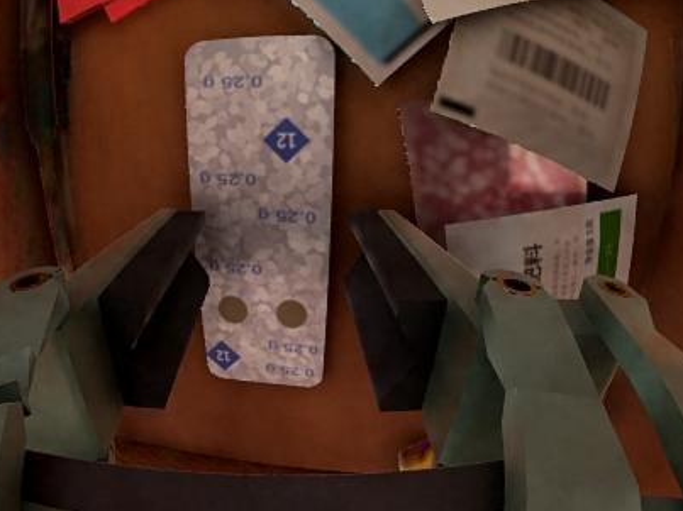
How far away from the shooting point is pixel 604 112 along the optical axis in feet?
0.301

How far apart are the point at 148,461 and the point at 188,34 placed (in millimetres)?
161

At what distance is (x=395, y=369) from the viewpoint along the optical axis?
0.064 m

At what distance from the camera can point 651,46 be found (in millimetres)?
88

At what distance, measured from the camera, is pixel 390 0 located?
0.271 feet

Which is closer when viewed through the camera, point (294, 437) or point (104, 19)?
point (104, 19)

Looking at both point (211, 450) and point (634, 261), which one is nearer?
point (634, 261)

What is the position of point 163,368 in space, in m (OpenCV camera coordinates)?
(-0.031, 0.019, 0.062)

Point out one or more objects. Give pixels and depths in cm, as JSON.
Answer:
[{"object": "white barcode sachet", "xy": [580, 54], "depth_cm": 8.8}, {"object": "blister pack", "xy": [256, 247], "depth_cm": 11.1}, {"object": "small pink sachet", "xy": [485, 180], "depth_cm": 10.3}, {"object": "red booklet", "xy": [129, 7], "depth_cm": 8.7}]

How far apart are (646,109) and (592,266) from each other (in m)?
0.053

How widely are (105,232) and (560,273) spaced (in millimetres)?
142

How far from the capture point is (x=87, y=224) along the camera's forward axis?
11.3 centimetres

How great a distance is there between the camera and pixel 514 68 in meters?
0.090

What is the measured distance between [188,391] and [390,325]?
0.324ft

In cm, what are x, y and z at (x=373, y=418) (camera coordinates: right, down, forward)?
(1.3, 5.9, 13.8)

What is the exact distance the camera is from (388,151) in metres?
0.105

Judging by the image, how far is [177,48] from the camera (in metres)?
0.095

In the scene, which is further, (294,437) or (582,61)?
(294,437)
